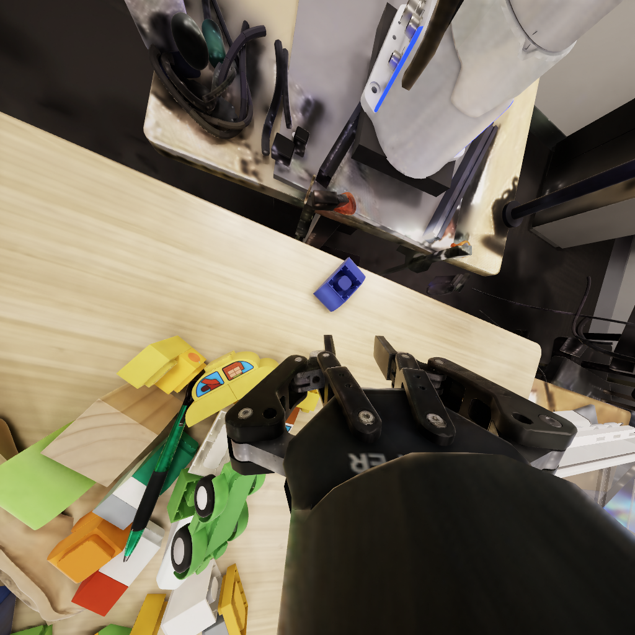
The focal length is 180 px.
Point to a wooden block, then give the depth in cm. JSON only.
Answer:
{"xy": [103, 460], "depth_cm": 14.2}

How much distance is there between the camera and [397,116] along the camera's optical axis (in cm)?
23.8

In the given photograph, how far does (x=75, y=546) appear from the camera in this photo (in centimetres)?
15.1

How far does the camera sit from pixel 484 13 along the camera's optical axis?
150 millimetres

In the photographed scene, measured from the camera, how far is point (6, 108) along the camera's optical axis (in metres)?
0.764

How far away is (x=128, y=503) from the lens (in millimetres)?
164

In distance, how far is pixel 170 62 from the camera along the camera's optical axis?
0.233 meters

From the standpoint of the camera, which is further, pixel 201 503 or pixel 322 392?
pixel 201 503

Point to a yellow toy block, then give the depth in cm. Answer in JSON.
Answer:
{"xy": [172, 359], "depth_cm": 16.0}

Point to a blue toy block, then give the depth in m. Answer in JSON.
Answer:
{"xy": [337, 283], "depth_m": 0.214}

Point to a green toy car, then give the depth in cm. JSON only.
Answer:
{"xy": [215, 515], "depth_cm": 15.5}

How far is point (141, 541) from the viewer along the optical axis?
17.7 centimetres

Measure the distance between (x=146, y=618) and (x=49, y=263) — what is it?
0.361 m

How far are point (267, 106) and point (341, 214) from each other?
0.630 feet

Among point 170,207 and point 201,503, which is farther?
point 170,207

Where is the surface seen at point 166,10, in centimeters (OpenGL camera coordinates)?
(-16.2, 32.9, -19.8)

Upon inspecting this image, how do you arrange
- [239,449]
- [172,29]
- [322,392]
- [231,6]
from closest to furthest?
[239,449] < [322,392] < [172,29] < [231,6]

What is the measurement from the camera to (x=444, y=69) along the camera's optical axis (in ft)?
0.615

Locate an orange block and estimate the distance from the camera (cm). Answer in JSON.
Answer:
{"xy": [87, 537], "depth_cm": 15.2}

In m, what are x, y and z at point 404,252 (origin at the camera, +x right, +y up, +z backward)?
(0.221, 0.165, -0.471)

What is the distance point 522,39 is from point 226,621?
1.982 feet

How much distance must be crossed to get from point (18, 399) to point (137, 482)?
13.0 cm
